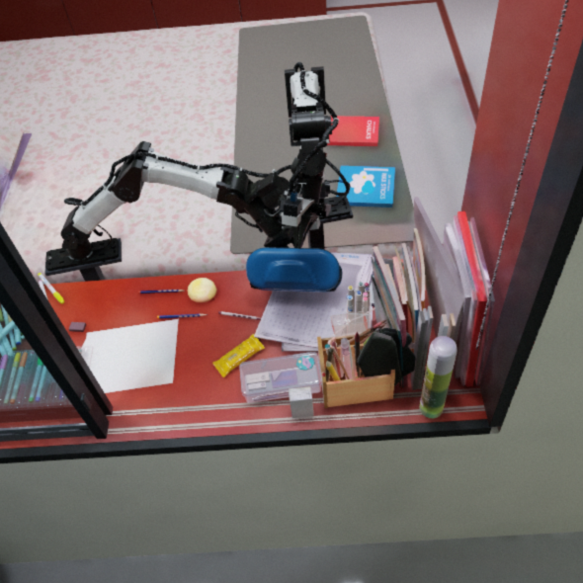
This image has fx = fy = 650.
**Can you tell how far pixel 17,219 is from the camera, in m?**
Approx. 2.41 m.

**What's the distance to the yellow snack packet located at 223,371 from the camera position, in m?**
Approx. 1.56 m.

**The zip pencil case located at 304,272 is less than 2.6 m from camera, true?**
Yes.

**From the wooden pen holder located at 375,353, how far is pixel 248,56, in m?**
Approx. 2.03 m.

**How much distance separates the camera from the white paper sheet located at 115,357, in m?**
Approx. 1.61 m.

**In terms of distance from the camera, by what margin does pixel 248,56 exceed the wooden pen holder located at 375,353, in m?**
Approx. 1.60 m.

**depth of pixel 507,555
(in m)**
Approx. 1.98 m.

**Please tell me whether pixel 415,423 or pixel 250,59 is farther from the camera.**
Pixel 250,59.

